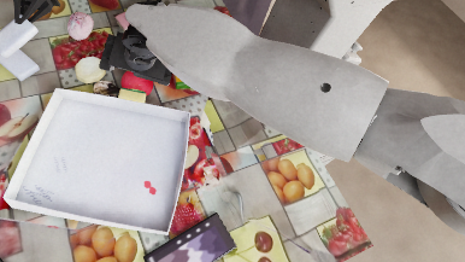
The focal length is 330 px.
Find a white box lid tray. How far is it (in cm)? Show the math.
Pixel: (75, 129)
Opposite edges: (27, 145), (182, 175)
Apparent span = √((182 - 27)² + (175 - 145)²) = 158 px
Actual span ≈ 31.5 cm
Distance from the camera = focal length · actual span / apparent span = 330 · 31.5 / 158 = 65.8 cm
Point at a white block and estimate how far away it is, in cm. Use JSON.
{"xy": [23, 34], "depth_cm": 68.7}
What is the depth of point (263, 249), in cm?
63.4
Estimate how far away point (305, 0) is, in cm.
77.9
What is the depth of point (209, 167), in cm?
70.8
